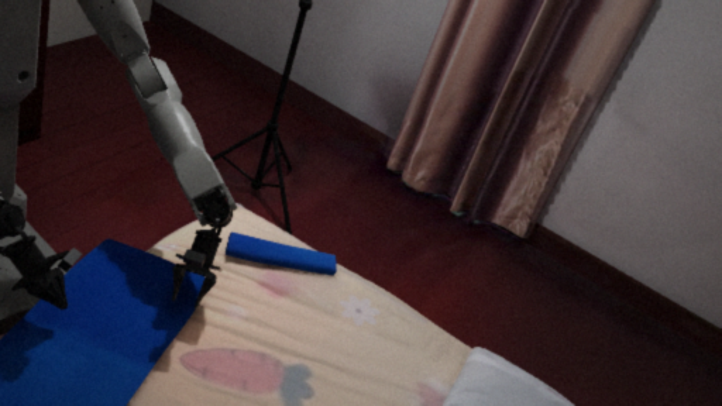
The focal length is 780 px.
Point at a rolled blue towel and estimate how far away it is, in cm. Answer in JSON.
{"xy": [254, 244], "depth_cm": 200.3}
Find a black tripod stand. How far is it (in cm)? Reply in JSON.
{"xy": [274, 134], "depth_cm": 294.2}
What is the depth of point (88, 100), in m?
3.308
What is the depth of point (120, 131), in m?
3.197
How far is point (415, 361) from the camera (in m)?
1.884
